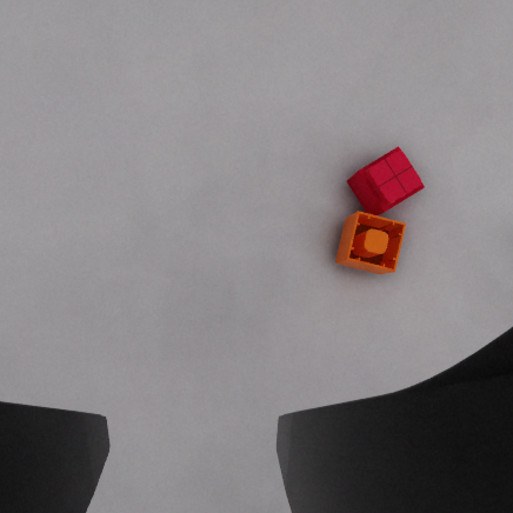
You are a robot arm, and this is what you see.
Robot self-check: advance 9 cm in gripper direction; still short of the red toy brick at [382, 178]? Yep.
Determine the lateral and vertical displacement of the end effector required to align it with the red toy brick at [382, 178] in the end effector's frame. Right by 11.3 cm / up by 6.2 cm.
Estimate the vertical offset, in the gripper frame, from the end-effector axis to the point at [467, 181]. Up by 5.8 cm.
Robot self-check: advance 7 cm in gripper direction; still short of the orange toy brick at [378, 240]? Yep.
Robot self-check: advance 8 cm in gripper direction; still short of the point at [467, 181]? Yep.
